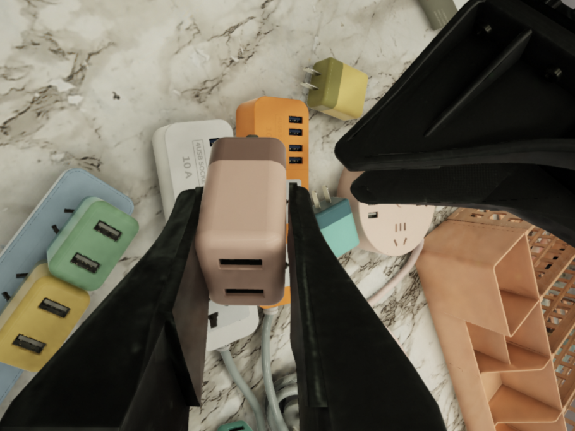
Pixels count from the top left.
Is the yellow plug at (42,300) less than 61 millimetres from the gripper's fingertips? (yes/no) No
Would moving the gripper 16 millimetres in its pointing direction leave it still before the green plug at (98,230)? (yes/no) Yes
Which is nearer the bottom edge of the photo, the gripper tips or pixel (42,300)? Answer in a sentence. Pixel (42,300) is closer to the bottom edge than the gripper tips.
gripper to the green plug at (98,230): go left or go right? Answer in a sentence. To reach the green plug at (98,230), the hand has to go left.
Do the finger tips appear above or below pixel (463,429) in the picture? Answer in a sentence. In the picture, the finger tips are above pixel (463,429).
